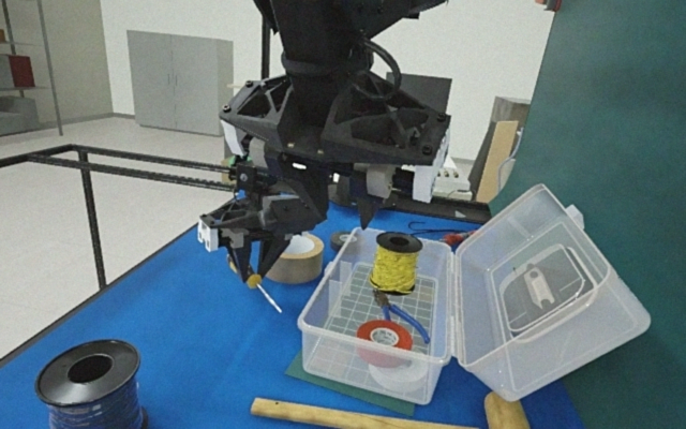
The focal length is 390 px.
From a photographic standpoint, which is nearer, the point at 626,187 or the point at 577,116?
the point at 626,187

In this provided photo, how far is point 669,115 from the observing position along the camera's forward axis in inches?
18.20

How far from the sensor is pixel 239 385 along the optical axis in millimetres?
455

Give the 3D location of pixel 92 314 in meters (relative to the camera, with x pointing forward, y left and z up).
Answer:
(0.544, 0.352, -0.141)

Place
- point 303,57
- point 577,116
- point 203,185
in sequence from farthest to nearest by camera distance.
point 203,185 → point 577,116 → point 303,57

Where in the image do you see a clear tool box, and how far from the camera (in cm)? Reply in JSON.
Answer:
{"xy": [539, 237], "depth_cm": 63.3}

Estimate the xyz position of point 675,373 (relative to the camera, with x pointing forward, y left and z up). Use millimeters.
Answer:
(381, -328, -157)

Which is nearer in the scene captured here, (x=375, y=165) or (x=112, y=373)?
(x=375, y=165)

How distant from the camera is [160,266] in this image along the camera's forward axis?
0.678 metres

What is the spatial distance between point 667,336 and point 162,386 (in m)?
0.552

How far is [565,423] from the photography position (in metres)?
0.450

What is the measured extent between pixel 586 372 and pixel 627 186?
25.3 cm

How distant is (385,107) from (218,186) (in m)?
0.920

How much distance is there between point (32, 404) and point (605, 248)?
2.390ft

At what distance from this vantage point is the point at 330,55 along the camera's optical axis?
0.203 metres

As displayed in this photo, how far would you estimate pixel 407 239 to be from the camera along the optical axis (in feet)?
2.193

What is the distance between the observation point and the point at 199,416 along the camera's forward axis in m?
0.411

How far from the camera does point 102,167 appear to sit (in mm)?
1105
